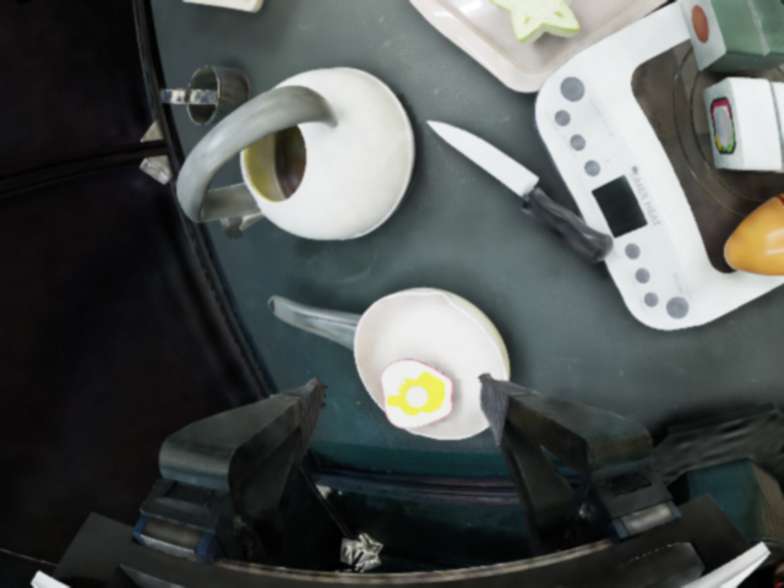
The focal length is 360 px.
- the spot at pixel (154, 412) ahead of fingertips along the gripper's pointing direction (cm): 10.4
- the toy food at (418, 395) lateral offset from the fingertips (cm; use signs: + is left): -1.6
- the toy kitchen knife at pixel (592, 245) left or right of hand: right
